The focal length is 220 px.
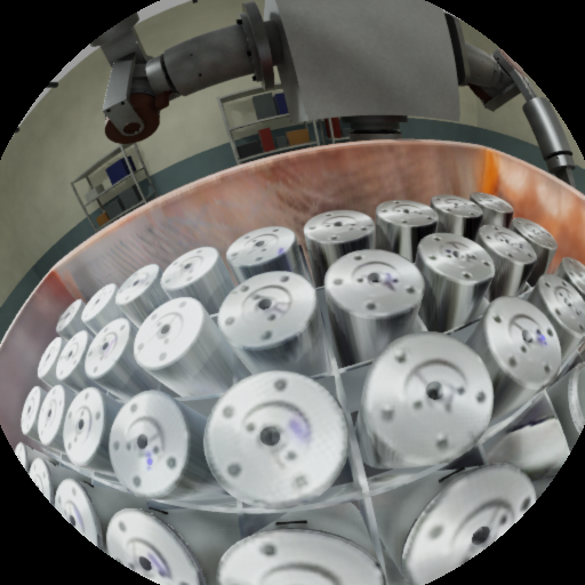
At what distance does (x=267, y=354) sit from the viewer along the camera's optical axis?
0.226 feet

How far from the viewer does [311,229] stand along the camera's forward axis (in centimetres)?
11.4

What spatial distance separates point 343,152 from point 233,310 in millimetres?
110

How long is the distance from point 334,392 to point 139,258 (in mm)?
157

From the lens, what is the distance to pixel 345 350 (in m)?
0.09

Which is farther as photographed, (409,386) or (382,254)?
(382,254)

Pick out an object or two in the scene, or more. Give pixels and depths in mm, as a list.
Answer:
- silver metal cylinder (437, 371): 48 mm

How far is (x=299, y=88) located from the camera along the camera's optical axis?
201 mm

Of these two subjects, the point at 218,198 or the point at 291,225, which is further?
the point at 291,225

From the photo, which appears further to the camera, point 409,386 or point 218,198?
point 218,198

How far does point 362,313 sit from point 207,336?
59 millimetres

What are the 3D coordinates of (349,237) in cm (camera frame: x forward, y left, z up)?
(10.2, -2.7, 2.7)

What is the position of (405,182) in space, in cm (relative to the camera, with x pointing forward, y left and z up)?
(12.9, -7.9, 7.8)

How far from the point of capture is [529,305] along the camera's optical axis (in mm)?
49

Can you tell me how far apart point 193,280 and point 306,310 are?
0.205 ft

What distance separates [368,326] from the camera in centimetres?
6.9

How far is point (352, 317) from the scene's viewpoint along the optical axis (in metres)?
0.07

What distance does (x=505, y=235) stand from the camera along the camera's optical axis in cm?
7.9
